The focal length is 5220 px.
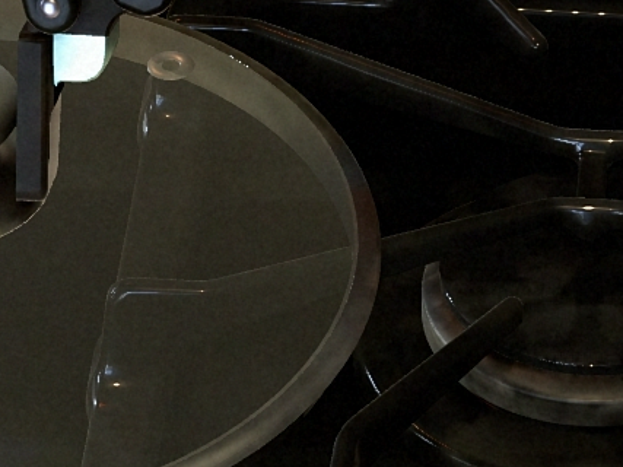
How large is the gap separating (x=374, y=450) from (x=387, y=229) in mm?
140

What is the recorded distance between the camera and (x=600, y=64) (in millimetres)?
1358

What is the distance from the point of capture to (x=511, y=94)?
1.349 m

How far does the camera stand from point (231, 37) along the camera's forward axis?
4.217 feet

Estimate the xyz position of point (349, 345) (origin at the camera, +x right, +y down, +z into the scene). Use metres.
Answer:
(0.008, 0.024, 1.127)

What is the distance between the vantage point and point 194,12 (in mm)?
1331

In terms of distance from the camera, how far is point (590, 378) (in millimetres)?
1232

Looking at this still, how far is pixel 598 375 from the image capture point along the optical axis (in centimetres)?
123.0

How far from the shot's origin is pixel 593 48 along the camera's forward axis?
1.336 meters

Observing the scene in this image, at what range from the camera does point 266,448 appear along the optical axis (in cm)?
111.5

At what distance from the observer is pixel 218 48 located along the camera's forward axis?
120.7cm

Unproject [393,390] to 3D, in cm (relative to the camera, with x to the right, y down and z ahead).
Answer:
(1.8, 3.5, 117.9)

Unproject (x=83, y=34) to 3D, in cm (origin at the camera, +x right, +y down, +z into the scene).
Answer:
(-4.9, -4.3, 111.5)
